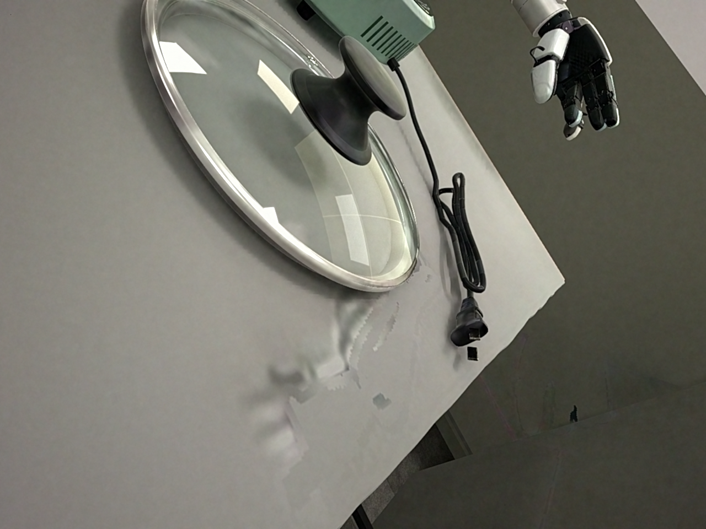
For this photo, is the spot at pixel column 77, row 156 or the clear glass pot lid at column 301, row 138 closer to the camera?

spot at pixel column 77, row 156

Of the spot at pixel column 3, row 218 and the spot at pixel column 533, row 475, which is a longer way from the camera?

spot at pixel column 533, row 475

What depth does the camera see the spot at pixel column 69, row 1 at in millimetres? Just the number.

182

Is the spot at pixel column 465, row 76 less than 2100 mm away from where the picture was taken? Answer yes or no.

Yes

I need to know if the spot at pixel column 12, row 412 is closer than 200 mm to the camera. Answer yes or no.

Yes

